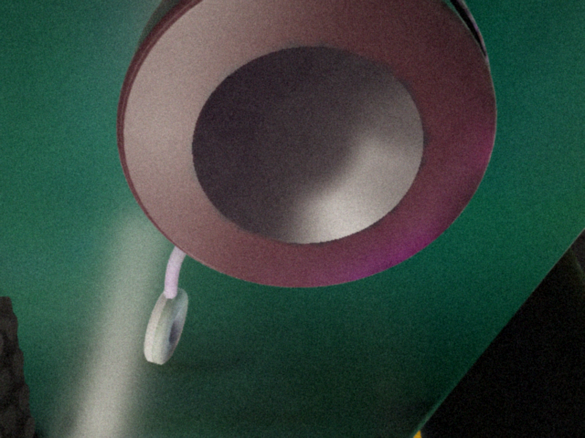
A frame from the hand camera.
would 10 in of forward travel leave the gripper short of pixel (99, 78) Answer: nope
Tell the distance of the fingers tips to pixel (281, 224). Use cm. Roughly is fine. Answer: 3 cm
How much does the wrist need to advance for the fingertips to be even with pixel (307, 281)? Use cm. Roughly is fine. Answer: 3 cm
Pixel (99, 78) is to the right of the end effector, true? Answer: nope
